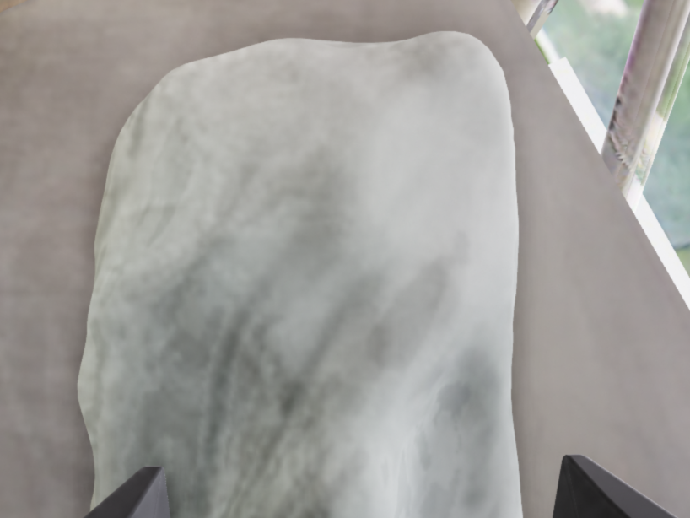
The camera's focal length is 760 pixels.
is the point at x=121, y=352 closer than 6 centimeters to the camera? No
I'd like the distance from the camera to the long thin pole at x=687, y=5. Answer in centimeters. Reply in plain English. The camera is separated from the long thin pole at x=687, y=5 by 31.2 centimeters.
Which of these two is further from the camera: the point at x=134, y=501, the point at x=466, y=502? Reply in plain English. Of the pair the point at x=134, y=501 and the point at x=466, y=502, the one farther out is the point at x=466, y=502.
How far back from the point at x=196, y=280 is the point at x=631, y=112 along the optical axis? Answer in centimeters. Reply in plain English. Along the viewing axis, the point at x=631, y=112 lies beyond the point at x=196, y=280 by 23.3 centimeters.
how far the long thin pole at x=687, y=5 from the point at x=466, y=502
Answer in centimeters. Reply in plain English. The distance separating the long thin pole at x=687, y=5 and the point at x=466, y=502 is roughly 25.3 centimeters.
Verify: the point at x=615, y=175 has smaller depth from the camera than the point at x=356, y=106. No
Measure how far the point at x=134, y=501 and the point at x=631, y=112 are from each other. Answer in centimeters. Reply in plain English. The estimated distance from the point at x=631, y=112 to the point at x=134, y=501 is 32.3 centimeters.
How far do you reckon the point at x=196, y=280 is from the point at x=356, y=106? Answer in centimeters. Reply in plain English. The point at x=196, y=280 and the point at x=356, y=106 sit about 4.3 centimeters from each other.
